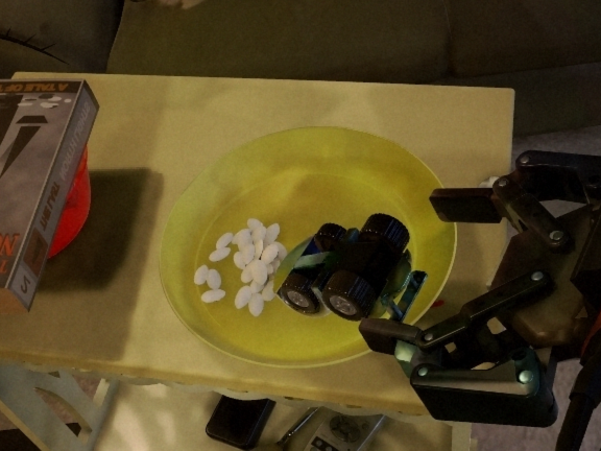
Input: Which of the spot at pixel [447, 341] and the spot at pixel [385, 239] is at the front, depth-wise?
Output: the spot at pixel [447, 341]
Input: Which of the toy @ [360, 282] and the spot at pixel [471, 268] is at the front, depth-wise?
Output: the toy @ [360, 282]
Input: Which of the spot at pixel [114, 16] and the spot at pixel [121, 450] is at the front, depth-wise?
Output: the spot at pixel [121, 450]
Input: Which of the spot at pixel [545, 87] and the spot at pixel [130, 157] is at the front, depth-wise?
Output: the spot at pixel [130, 157]
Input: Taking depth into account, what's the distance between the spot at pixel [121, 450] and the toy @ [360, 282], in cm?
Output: 49.1 cm
